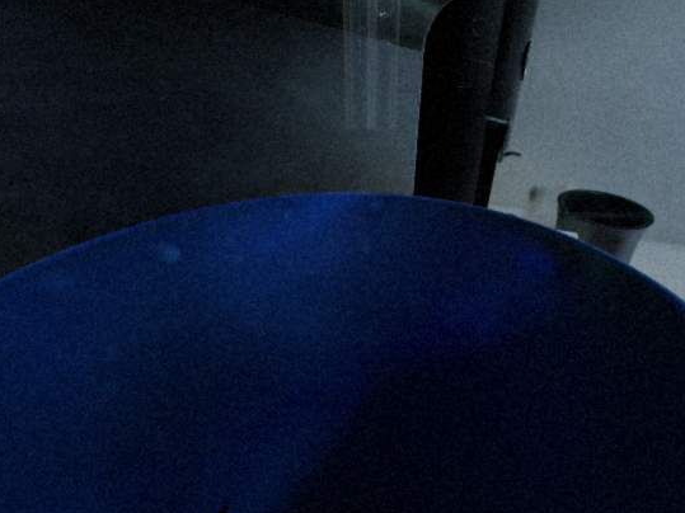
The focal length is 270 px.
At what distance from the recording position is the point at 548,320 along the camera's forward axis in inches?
1.97

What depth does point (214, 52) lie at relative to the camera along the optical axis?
0.084 metres

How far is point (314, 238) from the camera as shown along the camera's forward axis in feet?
0.278

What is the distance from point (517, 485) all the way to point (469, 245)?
0.051 meters

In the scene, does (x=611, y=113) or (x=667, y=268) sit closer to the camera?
(x=667, y=268)

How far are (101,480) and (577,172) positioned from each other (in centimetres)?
112.3

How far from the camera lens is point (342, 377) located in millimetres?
105

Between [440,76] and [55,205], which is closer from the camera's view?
[55,205]

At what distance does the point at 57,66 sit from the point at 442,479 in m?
0.159

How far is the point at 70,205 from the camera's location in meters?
0.079

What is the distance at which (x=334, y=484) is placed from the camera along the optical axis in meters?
0.125

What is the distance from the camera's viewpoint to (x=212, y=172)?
0.315 feet

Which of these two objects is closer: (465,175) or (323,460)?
(323,460)

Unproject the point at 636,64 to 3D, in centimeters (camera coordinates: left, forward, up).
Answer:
(-78.7, 62.5, 51.5)

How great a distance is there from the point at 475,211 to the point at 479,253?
0.035 ft

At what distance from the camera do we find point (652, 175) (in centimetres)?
68.8

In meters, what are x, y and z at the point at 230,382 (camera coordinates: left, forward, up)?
(0.031, 0.083, -0.036)

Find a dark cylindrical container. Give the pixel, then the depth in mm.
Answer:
(609,211), 591 mm
